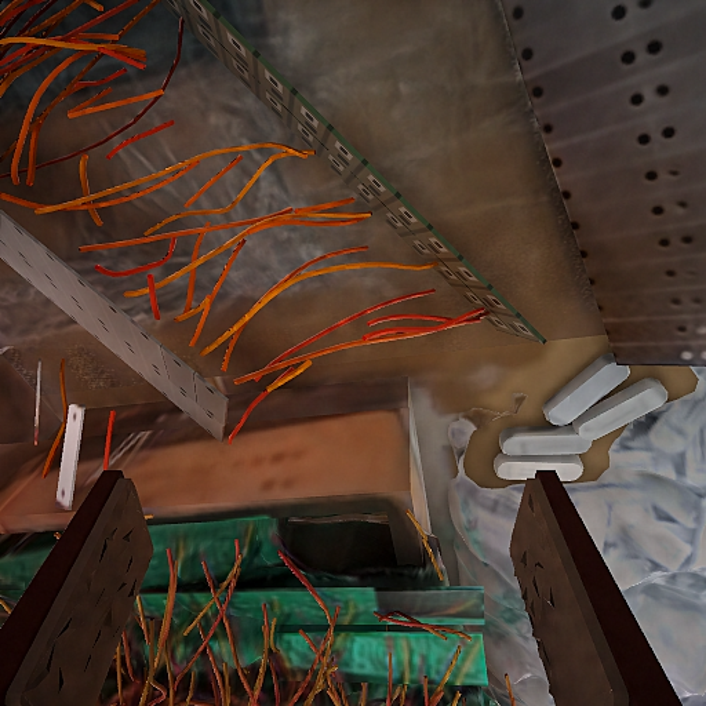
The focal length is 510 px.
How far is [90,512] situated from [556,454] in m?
0.307

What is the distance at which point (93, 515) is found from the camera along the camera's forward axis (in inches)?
3.50

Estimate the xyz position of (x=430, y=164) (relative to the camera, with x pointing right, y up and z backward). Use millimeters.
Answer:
(39, 95, -257)

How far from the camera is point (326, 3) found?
22.6 cm

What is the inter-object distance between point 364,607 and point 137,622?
112 mm

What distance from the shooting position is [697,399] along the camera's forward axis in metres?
0.310

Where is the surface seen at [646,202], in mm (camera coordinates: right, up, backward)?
(129, 66, -224)

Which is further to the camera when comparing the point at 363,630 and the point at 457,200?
the point at 457,200

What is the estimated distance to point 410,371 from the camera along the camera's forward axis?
0.322 metres

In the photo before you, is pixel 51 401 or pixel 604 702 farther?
pixel 51 401

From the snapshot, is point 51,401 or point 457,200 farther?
point 51,401

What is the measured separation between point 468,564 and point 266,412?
19.8cm

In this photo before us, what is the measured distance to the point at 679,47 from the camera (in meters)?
0.184

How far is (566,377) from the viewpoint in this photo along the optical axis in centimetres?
31.4

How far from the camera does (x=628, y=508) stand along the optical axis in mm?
338

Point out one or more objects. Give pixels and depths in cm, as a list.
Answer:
- circuit board panel [226, 59]: 21.7 cm
- elongated block [606, 368]: 29.9 cm
- grey rectangular panel [215, 403]: 20.0 cm

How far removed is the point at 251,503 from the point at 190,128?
18.7 cm

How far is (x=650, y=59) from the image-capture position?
192 millimetres
